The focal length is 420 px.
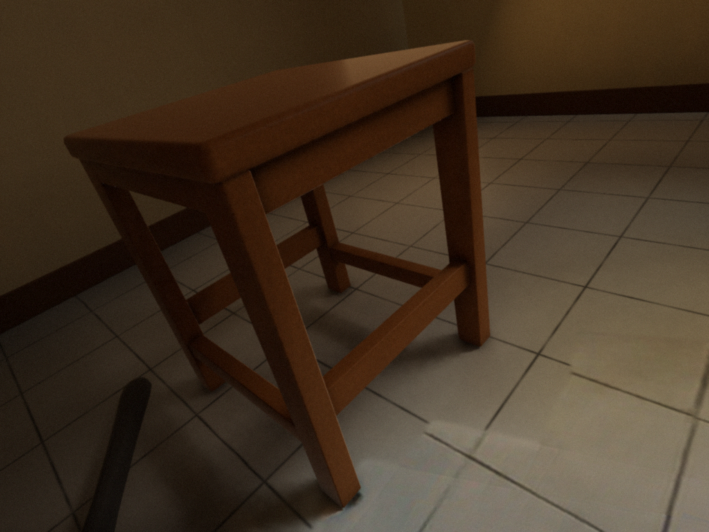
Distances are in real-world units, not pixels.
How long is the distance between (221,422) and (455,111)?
587mm

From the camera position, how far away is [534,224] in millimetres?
1011

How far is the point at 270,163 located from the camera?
13.75 inches

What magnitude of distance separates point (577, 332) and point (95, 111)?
1.30m

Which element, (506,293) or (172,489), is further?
(506,293)

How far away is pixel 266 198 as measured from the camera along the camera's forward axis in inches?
13.95

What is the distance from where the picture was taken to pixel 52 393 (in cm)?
85.1

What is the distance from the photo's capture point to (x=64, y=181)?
115.6 centimetres

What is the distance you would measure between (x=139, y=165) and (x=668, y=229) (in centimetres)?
98.1

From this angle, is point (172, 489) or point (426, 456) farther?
point (172, 489)

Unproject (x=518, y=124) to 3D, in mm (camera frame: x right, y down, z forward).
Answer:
(667, -576, 1713)

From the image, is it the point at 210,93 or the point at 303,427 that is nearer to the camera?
the point at 303,427

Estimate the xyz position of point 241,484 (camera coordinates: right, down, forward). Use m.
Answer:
(-0.157, 0.303, 0.583)

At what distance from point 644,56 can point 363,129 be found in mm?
1520

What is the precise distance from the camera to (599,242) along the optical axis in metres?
0.89

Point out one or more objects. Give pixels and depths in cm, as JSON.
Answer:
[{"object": "wooden stool", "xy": [345, 122], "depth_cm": 37.7}]

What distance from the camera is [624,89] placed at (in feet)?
4.94

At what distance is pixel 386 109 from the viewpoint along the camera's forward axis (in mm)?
432
